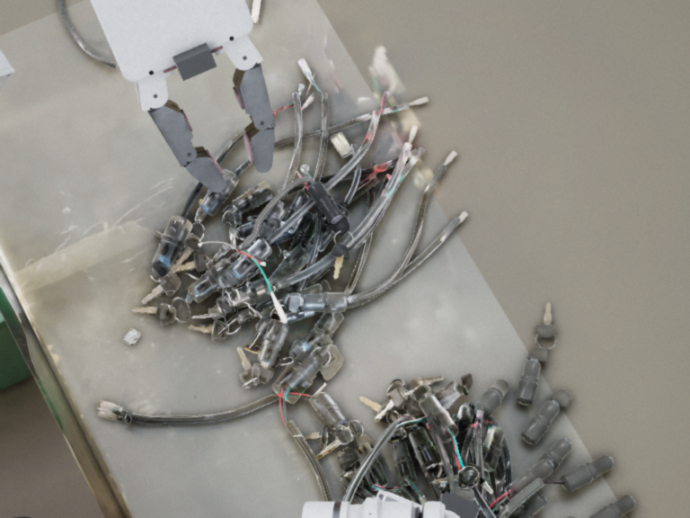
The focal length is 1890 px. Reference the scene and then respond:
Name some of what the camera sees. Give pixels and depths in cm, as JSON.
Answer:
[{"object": "black switch", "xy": [464, 478], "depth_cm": 215.4}, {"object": "ignition switch", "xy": [424, 398], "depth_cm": 221.8}]

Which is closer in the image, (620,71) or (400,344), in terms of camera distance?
(400,344)

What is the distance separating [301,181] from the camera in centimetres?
235.3

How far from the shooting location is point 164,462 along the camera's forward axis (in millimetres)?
2249

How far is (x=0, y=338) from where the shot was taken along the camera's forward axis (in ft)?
9.66

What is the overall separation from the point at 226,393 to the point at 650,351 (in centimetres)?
52.1

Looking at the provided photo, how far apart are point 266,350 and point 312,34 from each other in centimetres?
46.4

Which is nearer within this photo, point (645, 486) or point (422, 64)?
point (645, 486)

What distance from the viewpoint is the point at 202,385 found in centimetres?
229.1

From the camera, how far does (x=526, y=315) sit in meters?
2.34

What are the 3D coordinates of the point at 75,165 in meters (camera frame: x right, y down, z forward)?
(-0.345, -0.120, 2.414)

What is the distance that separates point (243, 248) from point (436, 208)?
0.26m

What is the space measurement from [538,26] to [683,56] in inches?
7.65

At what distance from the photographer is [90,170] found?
7.910 ft

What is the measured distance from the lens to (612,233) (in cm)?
238.5

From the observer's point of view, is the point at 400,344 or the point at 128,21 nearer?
the point at 128,21

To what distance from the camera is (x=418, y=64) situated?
2484mm

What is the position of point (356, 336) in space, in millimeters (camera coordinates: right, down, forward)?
(14, 95, 2321)
